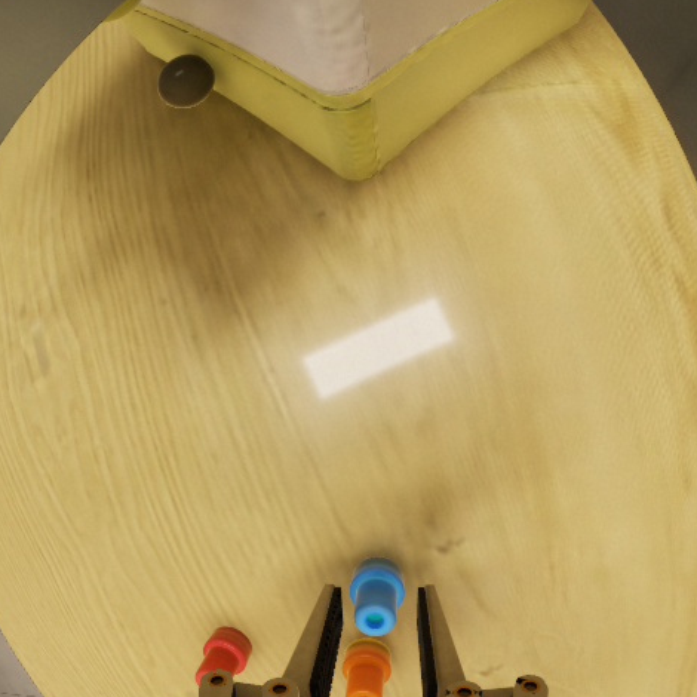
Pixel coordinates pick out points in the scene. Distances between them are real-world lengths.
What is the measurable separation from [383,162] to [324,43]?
93 mm

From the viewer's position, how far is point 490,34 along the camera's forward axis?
136 mm

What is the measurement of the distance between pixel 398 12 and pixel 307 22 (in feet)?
0.090

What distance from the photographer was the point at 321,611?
0.438 feet

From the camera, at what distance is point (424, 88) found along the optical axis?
14.5 centimetres

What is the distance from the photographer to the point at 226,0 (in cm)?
9.2

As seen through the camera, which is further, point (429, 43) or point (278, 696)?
point (429, 43)

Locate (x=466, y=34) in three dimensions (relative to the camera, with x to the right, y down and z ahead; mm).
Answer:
(39, -124, 125)

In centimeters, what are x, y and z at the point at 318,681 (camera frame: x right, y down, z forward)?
(-1.2, 9.7, 9.4)

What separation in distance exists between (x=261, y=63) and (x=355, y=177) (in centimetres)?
7.2

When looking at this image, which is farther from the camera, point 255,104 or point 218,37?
point 255,104

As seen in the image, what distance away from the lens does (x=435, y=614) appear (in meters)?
0.127

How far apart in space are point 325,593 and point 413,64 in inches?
8.02

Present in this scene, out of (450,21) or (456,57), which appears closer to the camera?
(450,21)

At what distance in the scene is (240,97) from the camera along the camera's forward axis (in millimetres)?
181

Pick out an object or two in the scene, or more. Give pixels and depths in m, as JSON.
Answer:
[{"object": "blue stepped cylinder", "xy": [368, 592], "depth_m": 0.154}, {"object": "orange stepped cylinder", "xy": [372, 674], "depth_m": 0.154}]

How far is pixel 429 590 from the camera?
0.145 m

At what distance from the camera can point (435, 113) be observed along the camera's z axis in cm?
17.5
